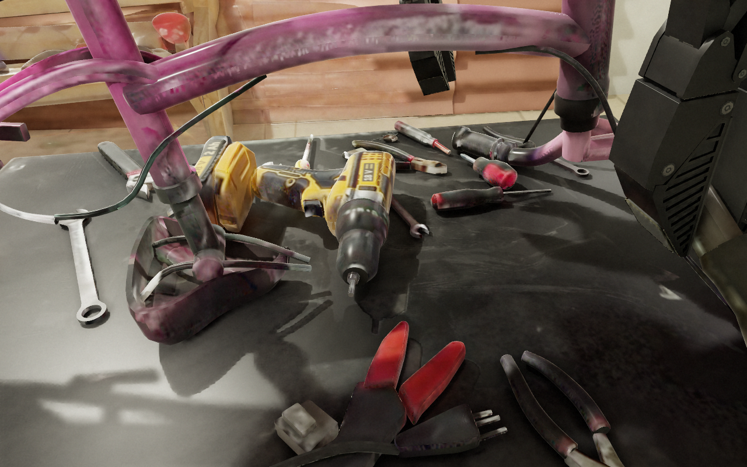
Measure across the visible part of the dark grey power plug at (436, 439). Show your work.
Physical size ≈ 6.4 cm
Opposite edges: (398, 456), (483, 419)
Apparent size = √((483 - 398)² + (456 - 419)²) = 93 px
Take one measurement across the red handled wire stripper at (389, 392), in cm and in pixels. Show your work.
Physical size ≈ 4.9 cm
Opposite edges: (365, 378), (423, 413)
Apparent size = √((423 - 365)² + (413 - 378)²) = 68 px
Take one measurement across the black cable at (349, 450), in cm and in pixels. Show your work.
Physical size ≈ 7.0 cm
Opposite edges: (290, 458), (395, 445)
Apparent size = √((395 - 290)² + (458 - 445)²) = 106 px
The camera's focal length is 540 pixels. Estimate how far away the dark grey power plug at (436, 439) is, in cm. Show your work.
Distance = focal length · physical size / apparent size = 540 · 6.4 / 93 = 37.2 cm
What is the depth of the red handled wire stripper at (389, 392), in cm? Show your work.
Distance = focal length · physical size / apparent size = 540 · 4.9 / 68 = 38.9 cm
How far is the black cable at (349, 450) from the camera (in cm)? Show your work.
Distance = focal length · physical size / apparent size = 540 · 7.0 / 106 = 35.7 cm
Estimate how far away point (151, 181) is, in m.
0.684
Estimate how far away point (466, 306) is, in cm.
49.0
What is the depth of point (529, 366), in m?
0.431
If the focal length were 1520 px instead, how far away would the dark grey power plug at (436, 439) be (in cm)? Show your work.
Distance = focal length · physical size / apparent size = 1520 · 6.4 / 93 = 104.6 cm
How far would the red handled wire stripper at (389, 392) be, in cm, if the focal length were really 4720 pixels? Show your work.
Distance = focal length · physical size / apparent size = 4720 · 4.9 / 68 = 340.1 cm
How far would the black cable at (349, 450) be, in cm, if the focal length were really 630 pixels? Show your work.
Distance = focal length · physical size / apparent size = 630 · 7.0 / 106 = 41.6 cm
